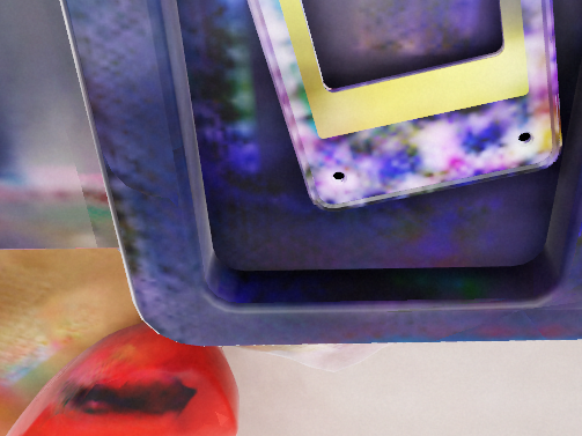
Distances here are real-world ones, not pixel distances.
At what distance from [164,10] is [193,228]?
0.147 ft

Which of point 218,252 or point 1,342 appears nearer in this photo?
point 218,252

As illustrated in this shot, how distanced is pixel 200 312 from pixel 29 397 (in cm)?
140.6

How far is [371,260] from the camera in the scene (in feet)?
0.549

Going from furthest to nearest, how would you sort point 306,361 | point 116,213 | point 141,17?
point 306,361 > point 116,213 > point 141,17

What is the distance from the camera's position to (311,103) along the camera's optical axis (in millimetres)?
138

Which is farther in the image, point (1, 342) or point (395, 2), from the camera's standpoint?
point (1, 342)

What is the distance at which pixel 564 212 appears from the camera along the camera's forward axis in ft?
0.485

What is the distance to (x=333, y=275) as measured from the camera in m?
0.167

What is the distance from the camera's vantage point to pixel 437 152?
14.3 centimetres

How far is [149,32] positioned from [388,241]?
0.071m

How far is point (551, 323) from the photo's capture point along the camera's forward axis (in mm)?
159

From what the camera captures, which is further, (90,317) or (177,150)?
(90,317)

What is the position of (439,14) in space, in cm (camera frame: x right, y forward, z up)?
(2.7, 13.2, 3.8)

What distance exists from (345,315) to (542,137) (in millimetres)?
57

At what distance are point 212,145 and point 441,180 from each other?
0.048m

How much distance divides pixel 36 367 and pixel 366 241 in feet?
4.417

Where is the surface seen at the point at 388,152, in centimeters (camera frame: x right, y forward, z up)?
(1.9, 14.3, 1.3)

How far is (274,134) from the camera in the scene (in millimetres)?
149

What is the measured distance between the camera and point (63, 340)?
1340 mm

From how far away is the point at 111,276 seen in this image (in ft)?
4.077

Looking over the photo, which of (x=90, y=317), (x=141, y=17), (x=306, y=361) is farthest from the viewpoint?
(x=90, y=317)

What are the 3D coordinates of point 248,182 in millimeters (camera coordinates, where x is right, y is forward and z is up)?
(-9, 156, 8)
